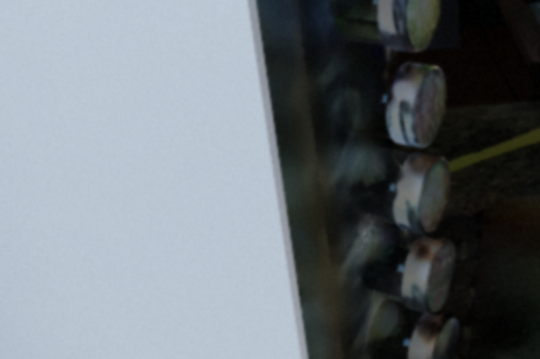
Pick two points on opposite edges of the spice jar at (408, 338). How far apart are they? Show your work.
True size: about 5.8 cm
Endpoints: (371, 326), (455, 354)
Apparent size = sqrt((455 - 371)^2 + (354 - 326)^2) = 89 px
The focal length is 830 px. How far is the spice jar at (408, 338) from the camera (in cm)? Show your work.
Depth = focal length * true size / apparent size = 830 * 5.8 / 89 = 54.1 cm
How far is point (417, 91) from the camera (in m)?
0.440
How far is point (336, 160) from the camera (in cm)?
46.6
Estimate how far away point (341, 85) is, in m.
0.461
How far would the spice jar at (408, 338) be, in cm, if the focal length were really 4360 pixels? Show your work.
Depth = focal length * true size / apparent size = 4360 * 5.8 / 89 = 284.1 cm
